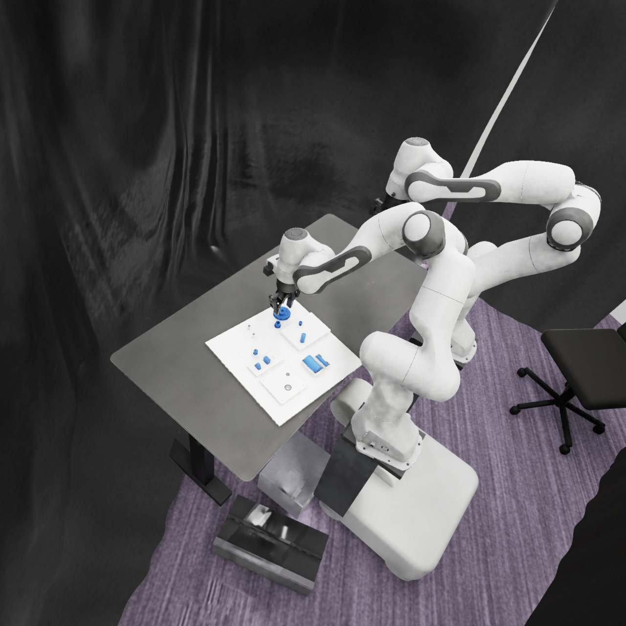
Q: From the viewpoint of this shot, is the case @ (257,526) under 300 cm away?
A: yes
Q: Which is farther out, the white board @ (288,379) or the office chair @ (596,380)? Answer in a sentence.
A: Of the white board @ (288,379) and the office chair @ (596,380), the more remote from the camera is the office chair.
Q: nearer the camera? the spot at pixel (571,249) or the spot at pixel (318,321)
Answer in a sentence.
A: Between the spot at pixel (571,249) and the spot at pixel (318,321), the lens is nearest to the spot at pixel (571,249).
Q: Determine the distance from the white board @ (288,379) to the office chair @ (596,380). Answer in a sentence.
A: Measured in 3D, the distance from the white board @ (288,379) to the office chair @ (596,380) is 153 cm.
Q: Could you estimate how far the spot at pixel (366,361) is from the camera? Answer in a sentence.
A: The spot at pixel (366,361) lies at roughly 109 cm from the camera.
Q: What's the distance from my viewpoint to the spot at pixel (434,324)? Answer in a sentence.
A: The spot at pixel (434,324) appears at a camera distance of 104 cm.
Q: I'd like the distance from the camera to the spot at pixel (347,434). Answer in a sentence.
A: Measured from the camera, the spot at pixel (347,434) is 131 cm away.
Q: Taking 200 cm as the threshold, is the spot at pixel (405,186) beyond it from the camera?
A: no
